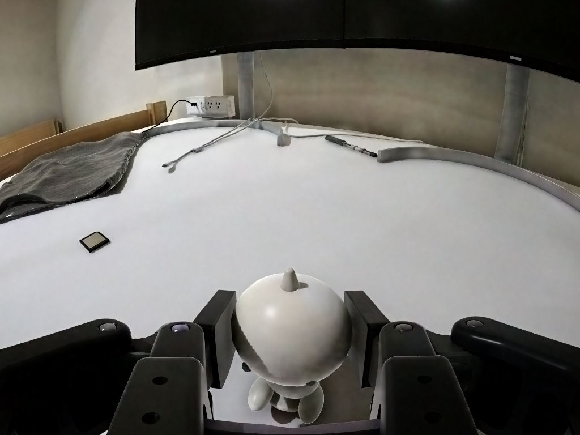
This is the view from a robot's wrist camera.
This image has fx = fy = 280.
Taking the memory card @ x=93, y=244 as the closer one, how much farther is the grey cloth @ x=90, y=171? About 18.5 centimetres
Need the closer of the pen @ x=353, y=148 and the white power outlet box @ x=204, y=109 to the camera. The pen
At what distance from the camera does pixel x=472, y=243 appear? About 22.4 centimetres
